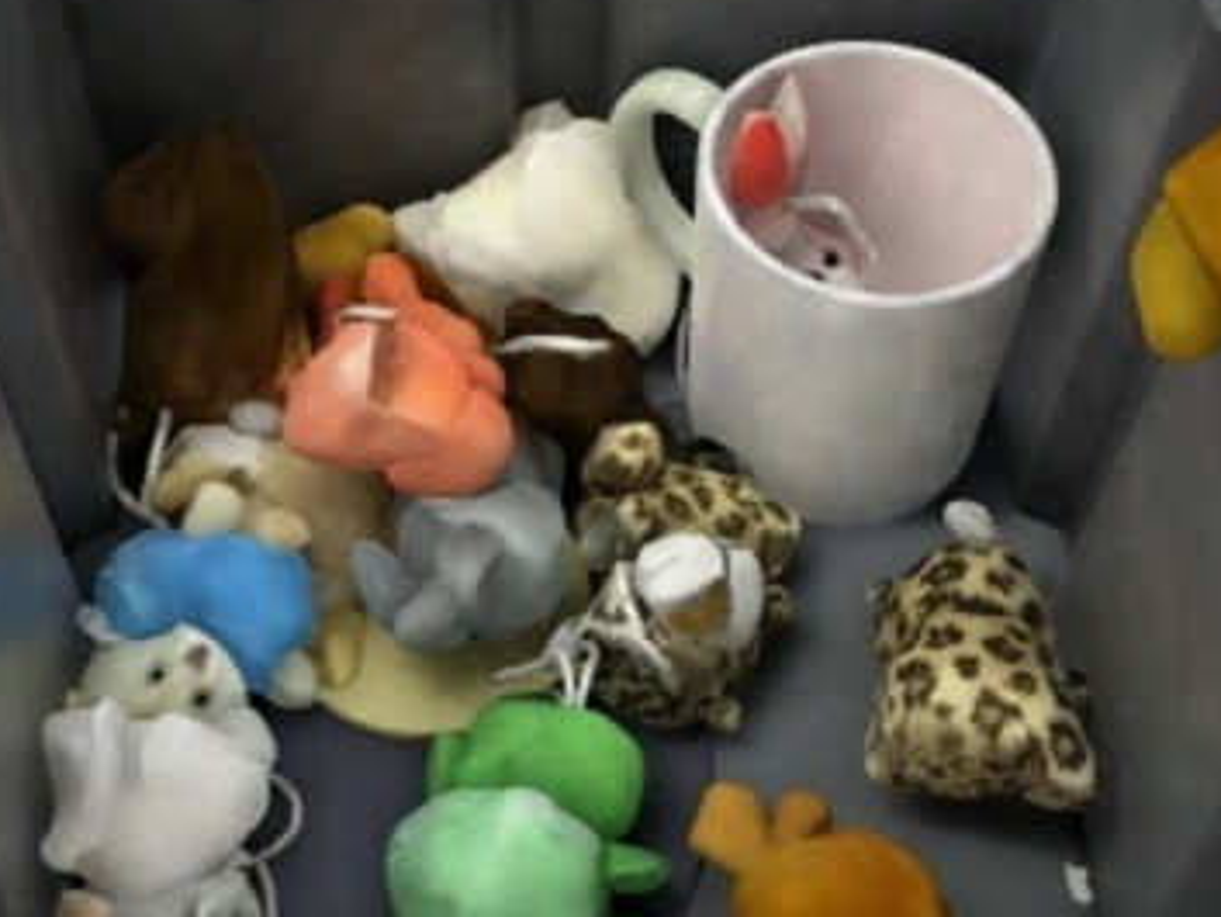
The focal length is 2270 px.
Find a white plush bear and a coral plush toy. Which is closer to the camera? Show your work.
White plush bear: pixel (153, 807), depth ≈ 44.0 cm
Coral plush toy: pixel (368, 382), depth ≈ 49.1 cm
Depths: 44.0 < 49.1
Closer: white plush bear
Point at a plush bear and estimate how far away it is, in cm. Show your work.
Position in the image: (250, 607)
Edge pixels: (93, 592), (314, 612)
Apparent span = √((314 - 93)² + (612 - 592)²) = 222 px
Real span ≈ 4.8 cm
Depth = focal length · real span / apparent span = 2270 · 4.8 / 222 = 49.1 cm
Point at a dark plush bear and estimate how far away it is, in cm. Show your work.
Position in the image: (562, 354)
Edge pixels: (515, 408), (639, 353)
Apparent span = √((639 - 515)² + (408 - 353)²) = 136 px
Real span ≈ 3.1 cm
Depth = focal length · real span / apparent span = 2270 · 3.1 / 136 = 51.7 cm
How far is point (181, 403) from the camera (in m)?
0.509
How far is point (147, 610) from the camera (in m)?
0.481
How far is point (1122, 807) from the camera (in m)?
0.468
